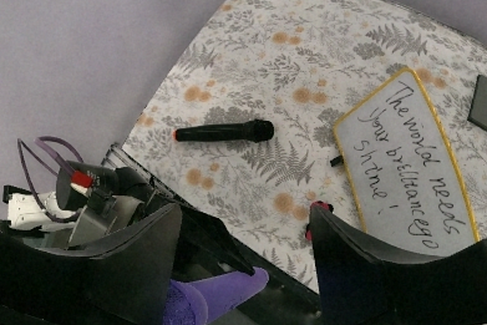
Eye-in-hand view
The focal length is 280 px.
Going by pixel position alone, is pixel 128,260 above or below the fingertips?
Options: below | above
below
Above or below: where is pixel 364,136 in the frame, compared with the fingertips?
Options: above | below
above
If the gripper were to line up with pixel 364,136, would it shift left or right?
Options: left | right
right
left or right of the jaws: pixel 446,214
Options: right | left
right
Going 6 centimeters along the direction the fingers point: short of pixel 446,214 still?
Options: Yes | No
Yes
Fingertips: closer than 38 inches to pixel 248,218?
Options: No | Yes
Yes
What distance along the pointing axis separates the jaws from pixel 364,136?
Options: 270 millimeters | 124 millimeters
270 millimeters
